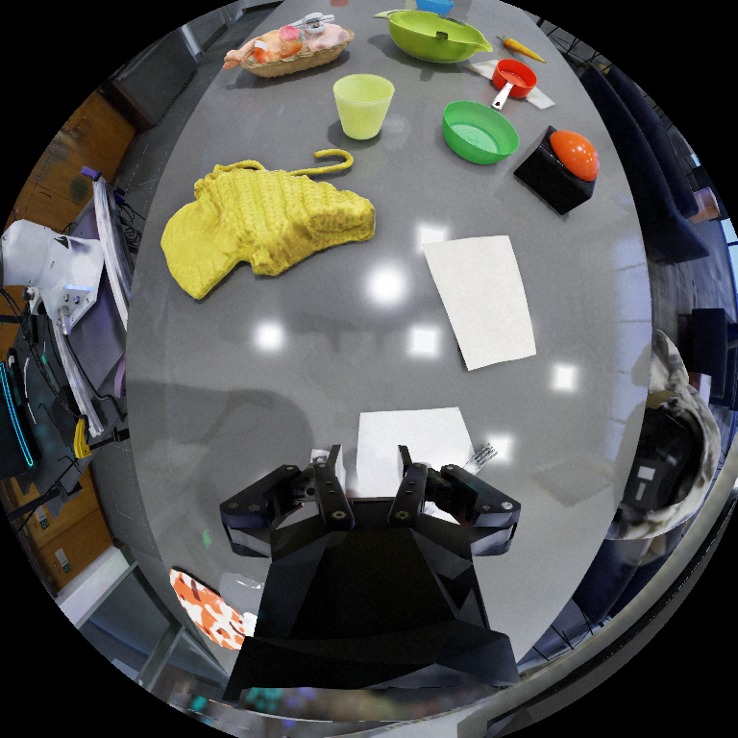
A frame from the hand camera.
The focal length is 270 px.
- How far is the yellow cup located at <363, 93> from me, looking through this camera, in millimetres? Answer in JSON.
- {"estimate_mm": 236}
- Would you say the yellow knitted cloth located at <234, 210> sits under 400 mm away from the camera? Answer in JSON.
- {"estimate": true}
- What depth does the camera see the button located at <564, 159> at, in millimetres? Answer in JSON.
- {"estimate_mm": 215}
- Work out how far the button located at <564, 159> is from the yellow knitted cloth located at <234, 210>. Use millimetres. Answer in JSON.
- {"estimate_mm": 433}
